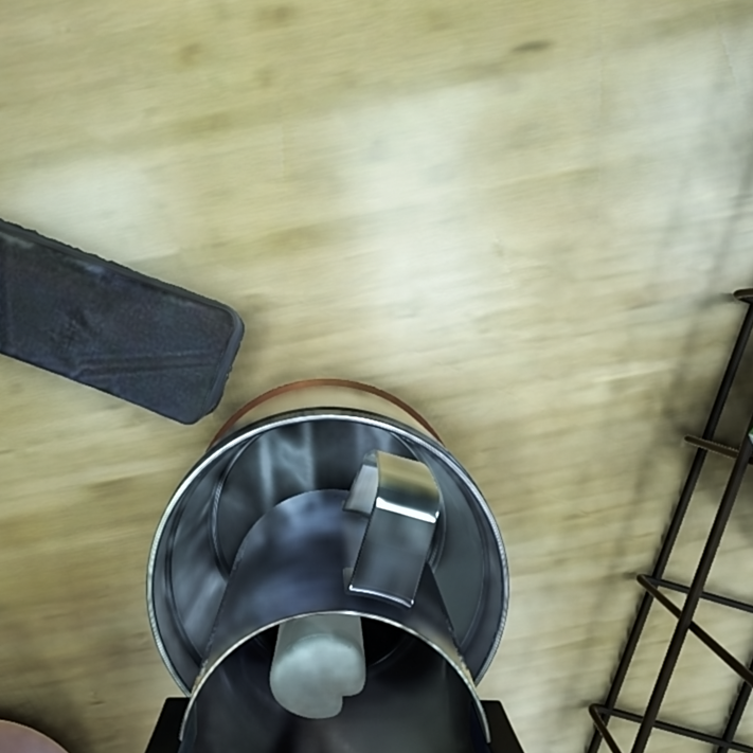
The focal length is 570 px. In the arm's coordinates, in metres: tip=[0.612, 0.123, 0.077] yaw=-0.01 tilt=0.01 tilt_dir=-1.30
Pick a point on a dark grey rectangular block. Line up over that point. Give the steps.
Dark grey rectangular block: pixel (54, 290)
Going straight down, the gripper lands at: (332, 662)
Error right in the picture ≈ -0.109 m
Error up in the picture ≈ 0.113 m
Picture right, in the arm's axes = (cos(yaw), sin(yaw)) = (cos(-0.01), sin(-0.01)) = (1.000, -0.010)
Picture up, in the arm's axes = (-sin(yaw), cos(yaw)) = (0.010, 1.000)
Move = error right * picture right + error up * picture up = -0.109 * (1.000, -0.010) + 0.113 * (0.010, 1.000) = (-0.108, 0.114) m
New position = tip + move = (0.612, 0.123) + (-0.108, 0.114) = (0.504, 0.237) m
Distance to move = sqrt((-0.108)^2 + 0.114^2) = 0.157 m
Lined up to begin with (within 0.02 m)? 0.157 >= 0.02, so no
